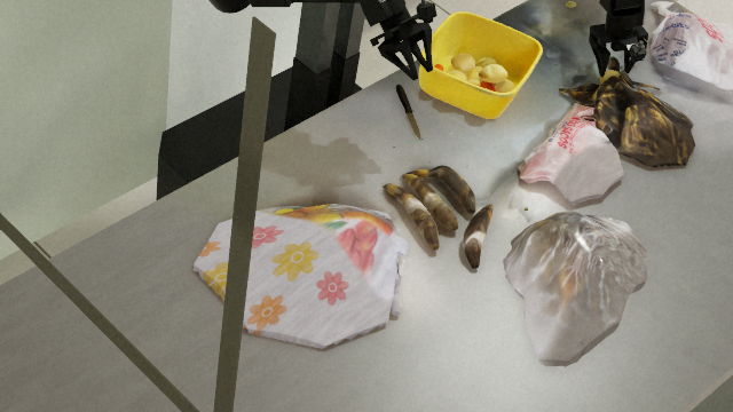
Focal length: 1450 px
[request] What distance is the white printed shopping bag at (703,55) from the camera at?
[reply] 2.97 m
[request] I need the actual distance from the crumpled plastic bag at (575,315) to the point at (556,131), not the on-screen one.
[reply] 0.47 m
[request] distance camera the single dark banana at (473,231)
[reply] 2.58 m
